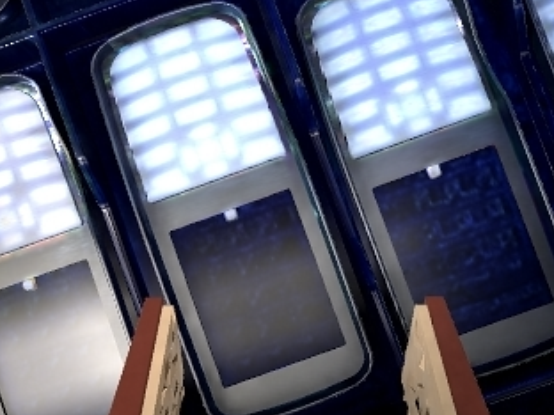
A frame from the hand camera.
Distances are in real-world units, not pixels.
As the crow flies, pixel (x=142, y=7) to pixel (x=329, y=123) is 2.5in.
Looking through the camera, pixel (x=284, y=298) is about 7.5in away.
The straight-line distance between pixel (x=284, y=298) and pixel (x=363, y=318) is 0.9in.
